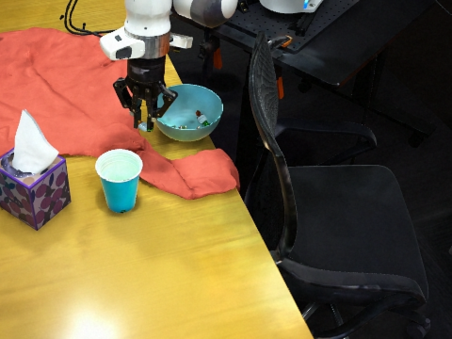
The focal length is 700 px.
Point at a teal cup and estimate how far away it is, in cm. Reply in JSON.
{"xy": [112, 167], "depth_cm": 149.7}
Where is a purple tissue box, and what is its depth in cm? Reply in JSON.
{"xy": [37, 202], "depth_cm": 142.5}
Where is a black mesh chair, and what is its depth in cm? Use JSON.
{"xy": [335, 216], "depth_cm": 185.3}
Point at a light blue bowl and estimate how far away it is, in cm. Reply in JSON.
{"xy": [212, 106], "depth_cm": 170.8}
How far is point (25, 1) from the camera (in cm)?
212.7
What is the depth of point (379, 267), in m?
1.725
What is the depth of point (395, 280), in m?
1.568
